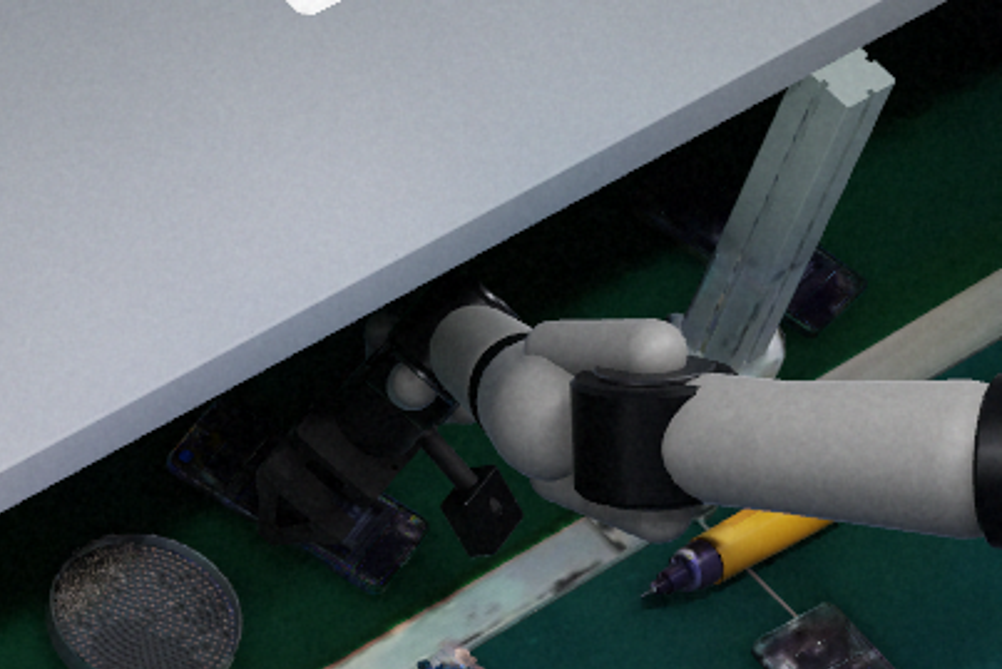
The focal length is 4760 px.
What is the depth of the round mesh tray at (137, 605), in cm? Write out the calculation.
Physical span ≈ 12.0 cm
Edges: (49, 587), (235, 649)
Apparent span = sqrt((235 - 49)^2 + (649 - 587)^2) = 196 px
Depth = focal length * physical span / apparent span = 4760 * 12.0 / 196 = 291.4 cm
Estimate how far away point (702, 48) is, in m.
2.683
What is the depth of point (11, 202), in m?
2.516
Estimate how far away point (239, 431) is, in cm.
301.9
